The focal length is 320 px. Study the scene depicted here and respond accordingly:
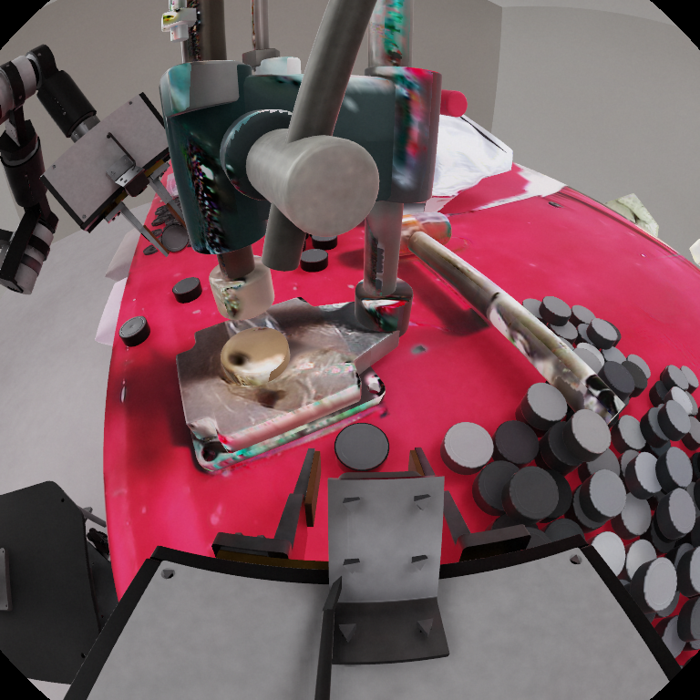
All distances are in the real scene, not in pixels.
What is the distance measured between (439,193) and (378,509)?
48.0 centimetres

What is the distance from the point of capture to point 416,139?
14.5 cm

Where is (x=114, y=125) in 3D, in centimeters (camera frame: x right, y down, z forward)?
(-24.3, -23.2, 20.4)

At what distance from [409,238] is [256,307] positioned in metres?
0.235

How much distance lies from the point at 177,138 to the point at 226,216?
1.79 inches

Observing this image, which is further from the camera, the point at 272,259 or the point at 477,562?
the point at 272,259

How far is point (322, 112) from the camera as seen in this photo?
0.230 ft

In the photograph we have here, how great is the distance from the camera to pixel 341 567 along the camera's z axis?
0.207 feet

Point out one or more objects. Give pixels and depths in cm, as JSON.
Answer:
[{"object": "press", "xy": [229, 154], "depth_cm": 9.6}, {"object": "black cap", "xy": [352, 451], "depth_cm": 18.9}, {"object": "heaped cap", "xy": [530, 498], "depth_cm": 14.7}, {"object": "mallet", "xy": [434, 232], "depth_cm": 36.0}]

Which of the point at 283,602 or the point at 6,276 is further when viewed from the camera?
the point at 6,276

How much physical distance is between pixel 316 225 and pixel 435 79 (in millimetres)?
130

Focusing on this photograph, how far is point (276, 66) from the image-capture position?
0.329 ft

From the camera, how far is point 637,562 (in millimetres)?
112

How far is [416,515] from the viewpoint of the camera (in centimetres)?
6.6

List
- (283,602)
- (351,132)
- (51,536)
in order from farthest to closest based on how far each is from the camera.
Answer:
1. (51,536)
2. (351,132)
3. (283,602)

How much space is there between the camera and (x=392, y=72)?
118 mm

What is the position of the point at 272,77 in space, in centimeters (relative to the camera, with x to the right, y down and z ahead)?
(-3.5, -12.1, 10.2)

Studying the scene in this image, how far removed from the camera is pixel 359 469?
181 millimetres
